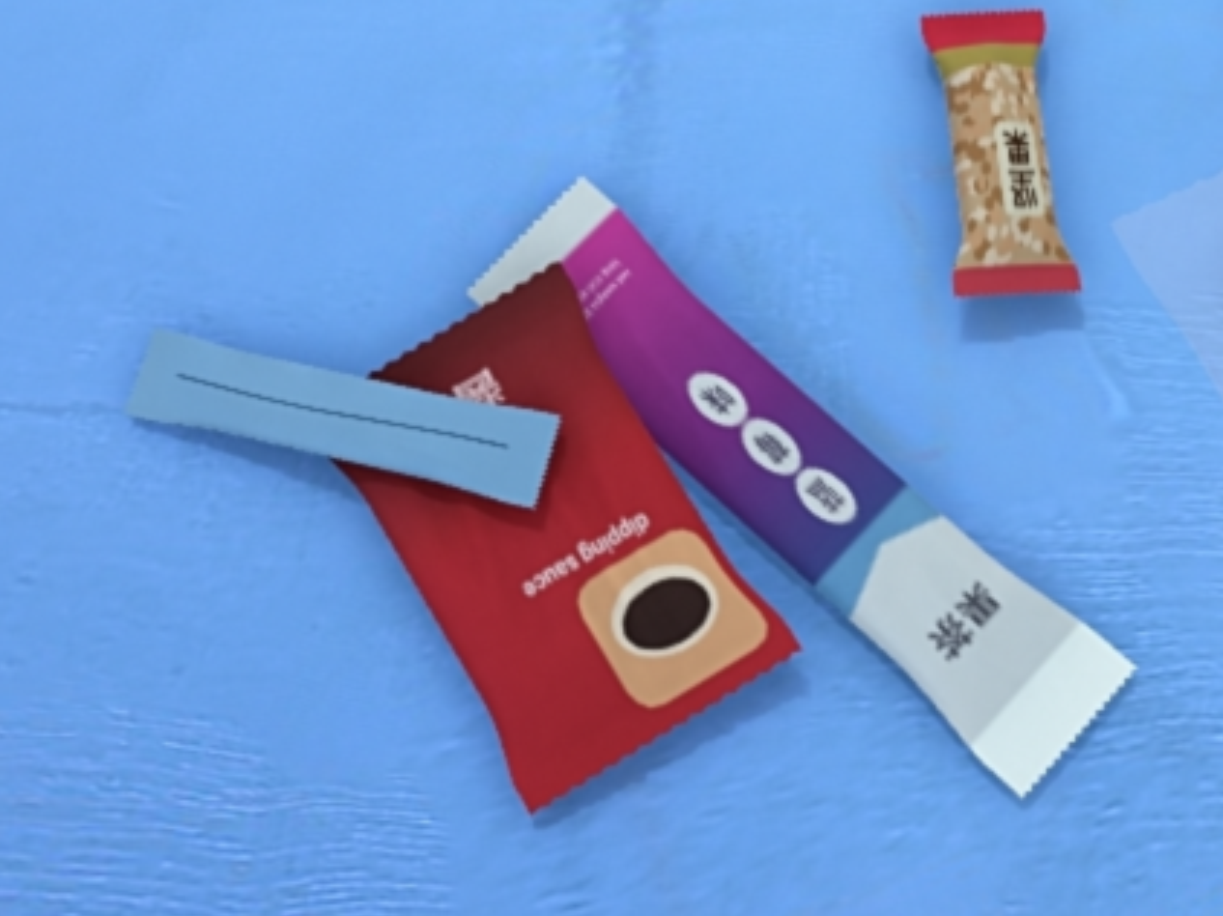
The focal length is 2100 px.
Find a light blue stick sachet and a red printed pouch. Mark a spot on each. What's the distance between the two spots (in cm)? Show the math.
Light blue stick sachet: at (210, 392), depth ≈ 45.5 cm
Red printed pouch: at (569, 688), depth ≈ 43.5 cm
Difference in the image plane ≈ 9.9 cm
Depth difference = 45.5 - 43.5 = 2.0 cm
Total distance = √(difference in the image plane² + depth difference²) = √(9.9² + 2.0²) = 10.1 cm
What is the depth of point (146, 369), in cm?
46.2
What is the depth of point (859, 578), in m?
0.442
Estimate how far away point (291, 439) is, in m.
0.448
